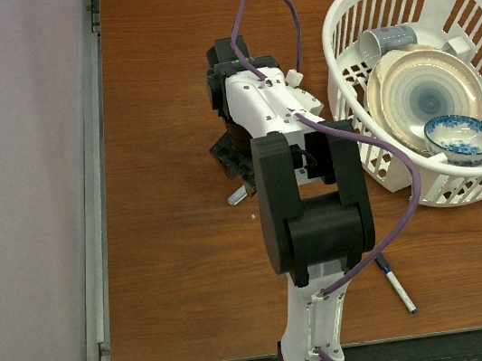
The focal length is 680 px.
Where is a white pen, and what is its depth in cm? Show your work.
Location: (394, 280)
Edge pixels: (388, 273), (415, 313)
Span in the image = √((415 − 388)² + (313 − 273)²) = 48 px
True span ≈ 6.9 cm
Distance from the camera = focal length × true span ÷ span in the image = 680 × 6.9 ÷ 48 = 97.8 cm
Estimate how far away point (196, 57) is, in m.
1.198
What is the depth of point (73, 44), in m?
1.113
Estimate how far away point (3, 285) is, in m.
0.581
